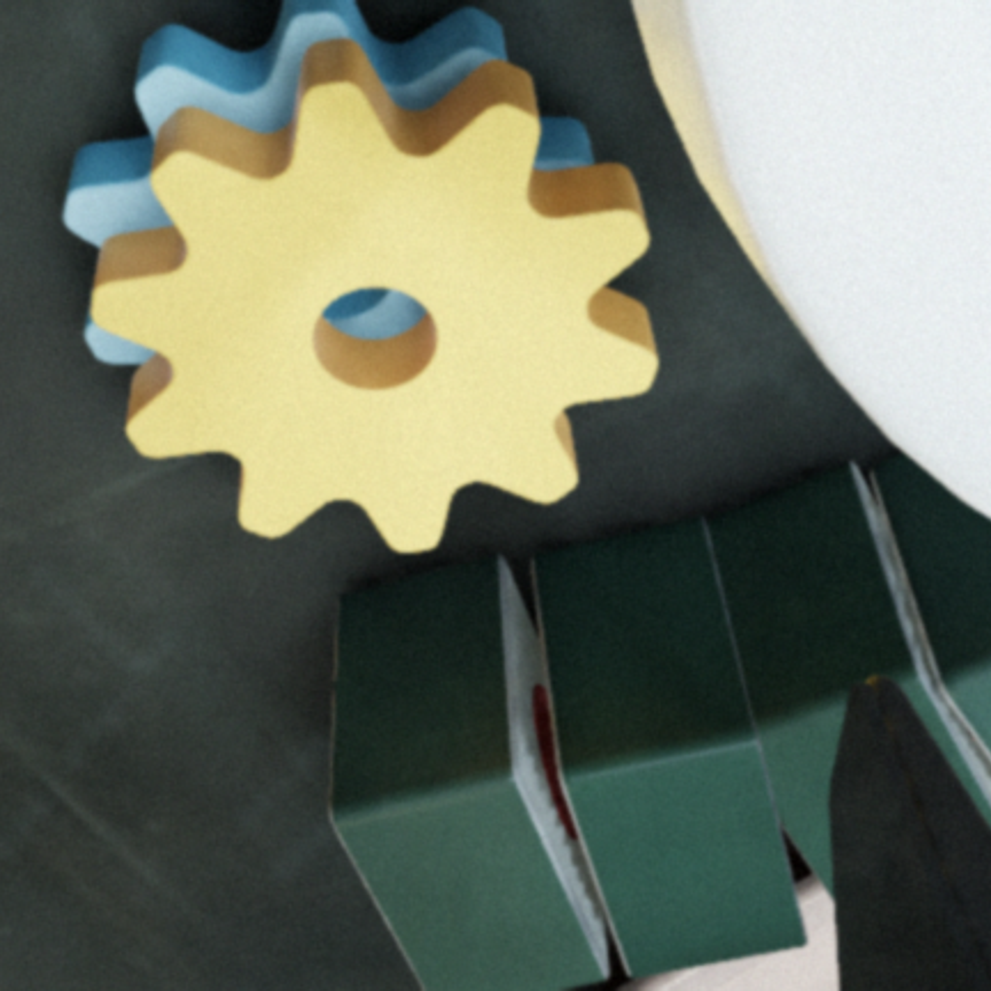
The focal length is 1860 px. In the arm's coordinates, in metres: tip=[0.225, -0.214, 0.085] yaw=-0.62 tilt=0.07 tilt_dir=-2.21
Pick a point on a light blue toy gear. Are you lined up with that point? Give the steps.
Light blue toy gear: pixel (239, 79)
Spot straight below the gripper: (318, 280)
Error right in the image ≈ -0.008 m
Error up in the image ≈ 0.014 m
Image right, in the arm's axes = (cos(yaw), sin(yaw)) = (cos(-0.62), sin(-0.62)) = (0.814, -0.581)
Image up, in the arm's axes = (-sin(yaw), cos(yaw)) = (0.581, 0.814)
Move = error right * image right + error up * image up = -0.008 * (0.814, -0.581) + 0.014 * (0.581, 0.814) = (0.002, 0.016) m
Goal = tip + move = (0.225, -0.214) + (0.002, 0.016) = (0.227, -0.198) m
Distance to move = sqrt(0.002^2 + 0.016^2) = 0.016 m
Lined up (within 0.02 m)? 0.016 < 0.02, so yes
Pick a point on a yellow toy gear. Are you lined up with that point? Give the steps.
Yellow toy gear: pixel (409, 402)
Spot straight below the gripper: (318, 280)
Error right in the image ≈ 0.009 m
Error up in the image ≈ -0.014 m
Image right, in the arm's axes = (cos(yaw), sin(yaw)) = (cos(-0.62), sin(-0.62)) = (0.814, -0.581)
Image up, in the arm's axes = (-sin(yaw), cos(yaw)) = (0.581, 0.814)
Move = error right * image right + error up * image up = 0.009 * (0.814, -0.581) + (-0.014) * (0.581, 0.814) = (-0.001, -0.017) m
Goal = tip + move = (0.225, -0.214) + (-0.001, -0.017) = (0.224, -0.231) m
Distance to move = sqrt((-0.001)^2 + (-0.017)^2) = 0.017 m
Lined up (within 0.02 m)? 0.017 < 0.02, so yes
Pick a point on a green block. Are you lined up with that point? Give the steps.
Green block: pixel (703, 882)
Spot straight below the gripper: (318, 280)
Error right in the image ≈ 0.041 m
Error up in the image ≈ -0.066 m
Image right, in the arm's axes = (cos(yaw), sin(yaw)) = (cos(-0.62), sin(-0.62)) = (0.814, -0.581)
Image up, in the arm's axes = (-sin(yaw), cos(yaw)) = (0.581, 0.814)
Move = error right * image right + error up * image up = 0.041 * (0.814, -0.581) + (-0.066) * (0.581, 0.814) = (-0.005, -0.078) m
Goal = tip + move = (0.225, -0.214) + (-0.005, -0.078) = (0.220, -0.292) m
Distance to move = sqrt((-0.005)^2 + (-0.078)^2) = 0.078 m
Lined up (within 0.02 m)? 0.078 >= 0.02, so no
